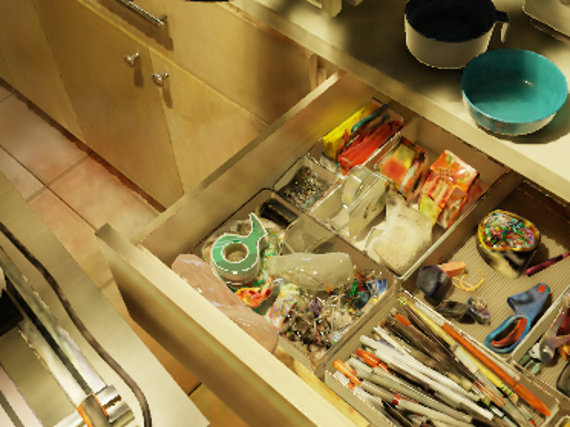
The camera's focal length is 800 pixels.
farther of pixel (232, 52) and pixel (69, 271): Pixel (232, 52).
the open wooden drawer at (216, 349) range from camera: 856 mm.
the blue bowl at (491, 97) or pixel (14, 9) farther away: Pixel (14, 9).
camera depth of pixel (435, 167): 1033 mm.
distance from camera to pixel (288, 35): 1069 mm.
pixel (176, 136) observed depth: 1574 mm.
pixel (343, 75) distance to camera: 1077 mm.
